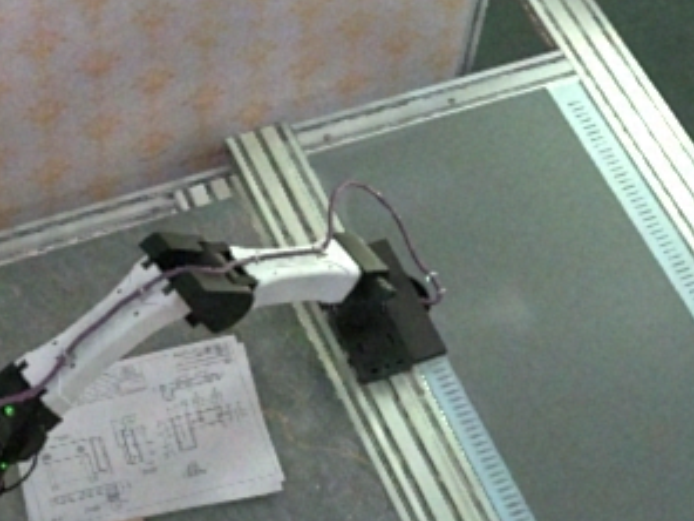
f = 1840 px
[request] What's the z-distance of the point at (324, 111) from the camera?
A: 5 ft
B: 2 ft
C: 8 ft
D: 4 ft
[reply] C
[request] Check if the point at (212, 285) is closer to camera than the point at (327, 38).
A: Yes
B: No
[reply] A
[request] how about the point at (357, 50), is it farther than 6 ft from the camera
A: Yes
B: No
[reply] A
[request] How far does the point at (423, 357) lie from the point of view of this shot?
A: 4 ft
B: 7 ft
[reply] B
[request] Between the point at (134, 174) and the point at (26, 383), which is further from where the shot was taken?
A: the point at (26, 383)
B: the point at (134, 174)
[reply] B
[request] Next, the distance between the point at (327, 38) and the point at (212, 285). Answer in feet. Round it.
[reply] 2 ft
